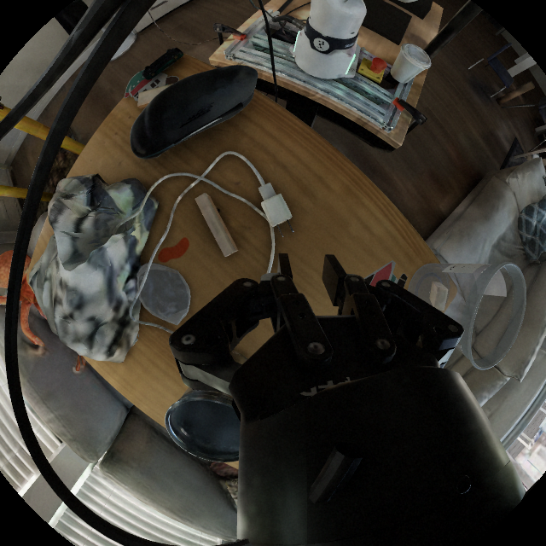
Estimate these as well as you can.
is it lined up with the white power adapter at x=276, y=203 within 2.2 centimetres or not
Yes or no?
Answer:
no
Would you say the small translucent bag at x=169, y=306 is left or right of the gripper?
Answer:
left
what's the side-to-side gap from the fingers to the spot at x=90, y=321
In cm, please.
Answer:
left by 24.7
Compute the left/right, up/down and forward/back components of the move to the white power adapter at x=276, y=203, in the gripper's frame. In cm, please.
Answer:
left by 1.8, up by 3.1 and forward by 9.3
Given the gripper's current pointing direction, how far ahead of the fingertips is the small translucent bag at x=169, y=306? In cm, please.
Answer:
6.7
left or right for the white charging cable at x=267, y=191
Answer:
left
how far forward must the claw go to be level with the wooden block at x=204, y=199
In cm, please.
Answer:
9.8
